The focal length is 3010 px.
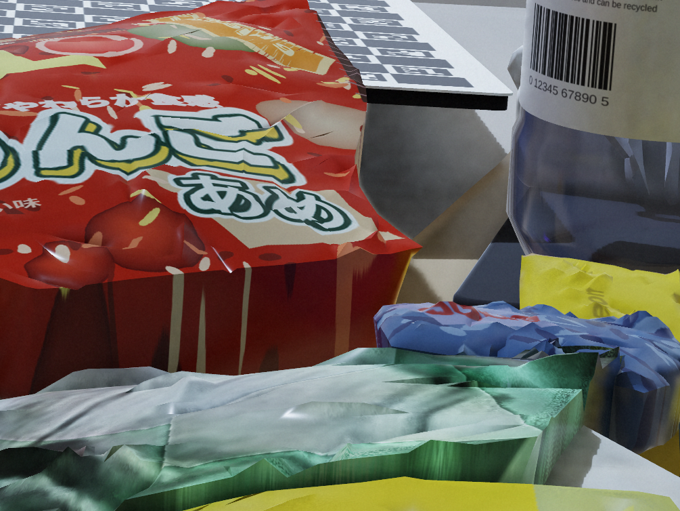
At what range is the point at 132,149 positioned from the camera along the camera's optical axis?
2.088 ft

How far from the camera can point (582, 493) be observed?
0.429 meters

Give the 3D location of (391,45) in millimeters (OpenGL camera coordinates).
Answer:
(15, 60, -862)

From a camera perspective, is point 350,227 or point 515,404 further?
point 350,227

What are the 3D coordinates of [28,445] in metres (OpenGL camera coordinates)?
(-0.051, -0.031, -0.497)

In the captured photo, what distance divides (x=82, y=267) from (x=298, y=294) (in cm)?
4.6

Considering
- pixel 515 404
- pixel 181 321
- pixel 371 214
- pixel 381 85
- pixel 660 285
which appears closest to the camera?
pixel 515 404

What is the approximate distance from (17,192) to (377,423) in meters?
0.164

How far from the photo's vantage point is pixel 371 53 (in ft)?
2.750

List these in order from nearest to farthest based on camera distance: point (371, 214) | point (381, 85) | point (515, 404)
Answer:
1. point (515, 404)
2. point (371, 214)
3. point (381, 85)

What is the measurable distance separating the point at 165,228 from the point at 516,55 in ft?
0.829

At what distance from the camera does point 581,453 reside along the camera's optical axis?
485mm

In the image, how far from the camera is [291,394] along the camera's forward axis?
1.605ft

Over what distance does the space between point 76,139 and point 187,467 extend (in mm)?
186

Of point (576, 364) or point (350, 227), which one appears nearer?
point (576, 364)

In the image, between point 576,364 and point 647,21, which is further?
point 647,21

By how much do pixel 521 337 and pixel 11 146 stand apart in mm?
145

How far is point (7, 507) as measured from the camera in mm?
476

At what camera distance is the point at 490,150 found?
34.56 inches

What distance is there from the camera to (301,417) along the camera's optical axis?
0.475 metres

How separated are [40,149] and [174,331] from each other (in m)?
0.062

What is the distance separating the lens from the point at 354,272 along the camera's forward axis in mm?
613

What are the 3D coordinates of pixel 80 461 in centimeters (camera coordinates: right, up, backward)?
(-4.1, -3.2, -47.5)
